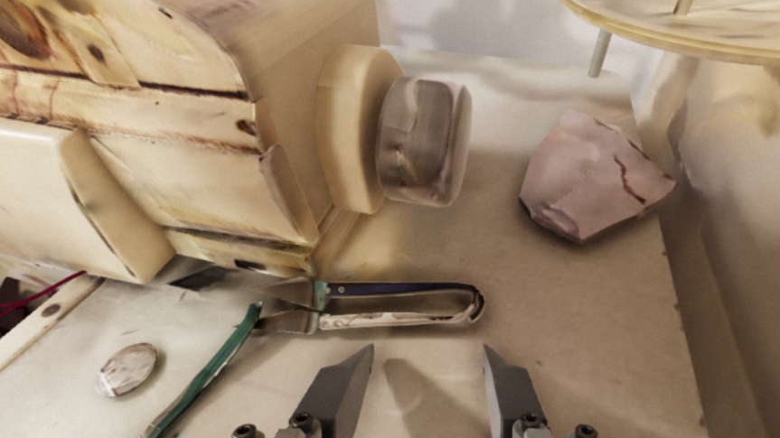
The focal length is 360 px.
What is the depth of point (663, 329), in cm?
17.1
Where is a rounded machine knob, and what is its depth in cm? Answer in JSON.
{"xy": [434, 147], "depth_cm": 15.8}
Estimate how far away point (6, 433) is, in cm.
13.9
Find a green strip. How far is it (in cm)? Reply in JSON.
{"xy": [212, 368], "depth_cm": 15.3}
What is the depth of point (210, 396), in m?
0.15
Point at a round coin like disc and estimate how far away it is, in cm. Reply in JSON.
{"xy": [125, 371], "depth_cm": 15.4}
